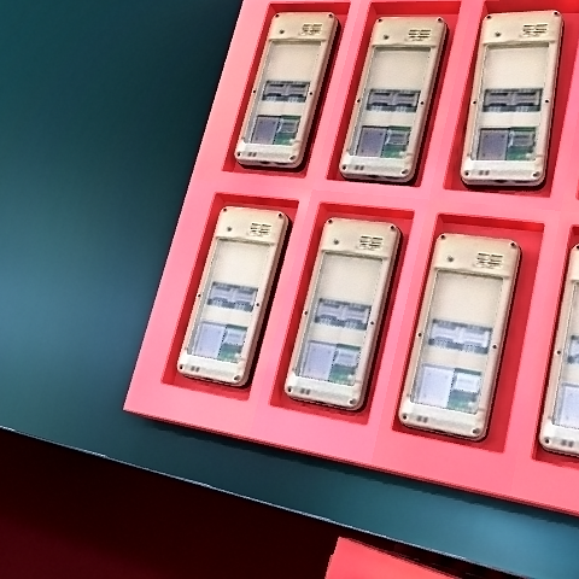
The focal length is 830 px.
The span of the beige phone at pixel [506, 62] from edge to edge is 0.049 m.
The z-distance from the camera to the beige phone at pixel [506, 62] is 0.506 m.
